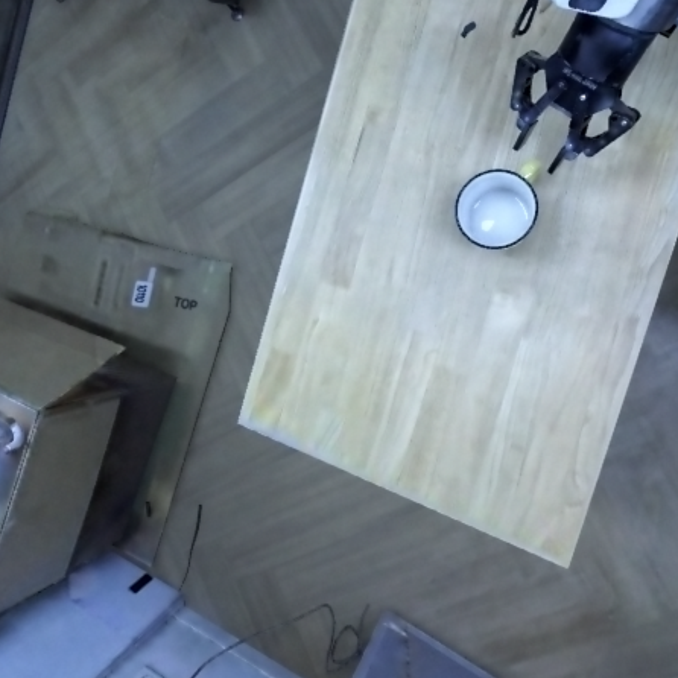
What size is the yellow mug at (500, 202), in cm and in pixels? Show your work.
Physical size ≈ 9.5 cm
Opposite edges: (456, 200), (537, 205)
Apparent size = √((537 − 456)² + (205 − 200)²) = 81 px
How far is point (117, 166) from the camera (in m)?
1.761
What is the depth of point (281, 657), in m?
1.529
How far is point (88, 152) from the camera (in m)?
1.802
